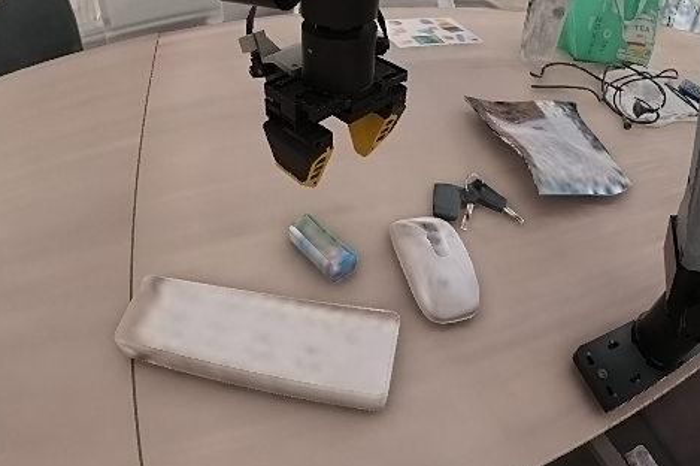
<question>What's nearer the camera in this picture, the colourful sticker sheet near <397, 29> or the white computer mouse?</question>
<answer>The white computer mouse.</answer>
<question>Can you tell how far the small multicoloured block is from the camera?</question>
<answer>0.463 m.</answer>
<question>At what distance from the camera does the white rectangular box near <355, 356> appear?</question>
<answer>0.365 m.</answer>
